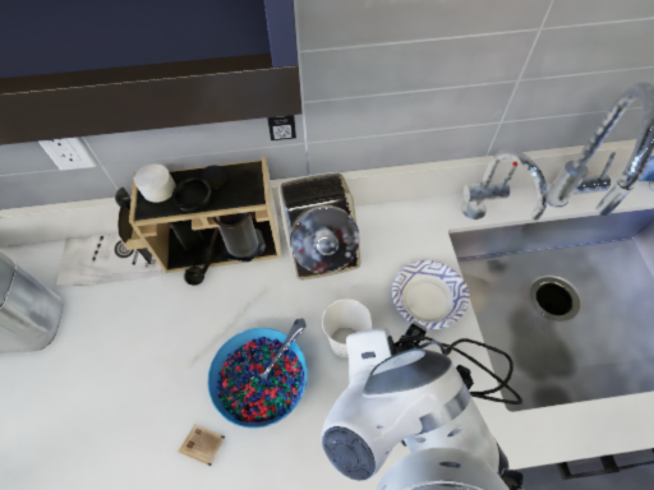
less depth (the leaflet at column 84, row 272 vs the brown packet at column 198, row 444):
the brown packet
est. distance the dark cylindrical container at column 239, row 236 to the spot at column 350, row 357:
357 millimetres
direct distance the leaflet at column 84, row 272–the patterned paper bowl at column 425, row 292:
733 millimetres
